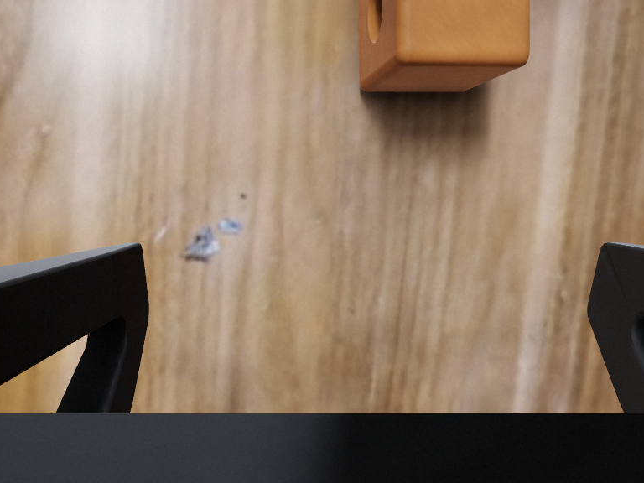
depth from camera for the spot at pixel (x=394, y=39)
(A) 40.8 cm (B) 19.4 cm (C) 85.7 cm
B
How far is the spot at pixel (x=465, y=366) from where the picture was taken?
(A) 25.9 cm (B) 44.7 cm
A
How much is the distance from the spot at pixel (x=245, y=287) to the spot at pixel (x=133, y=135)?
(A) 6.8 cm (B) 3.3 cm
A
distance camera the spot at pixel (x=211, y=207)
(A) 23.9 cm (B) 11.7 cm (C) 16.7 cm (D) 34.2 cm
A
depth from camera for the spot at pixel (x=474, y=340)
(A) 25.9 cm (B) 46.7 cm (C) 14.4 cm
A
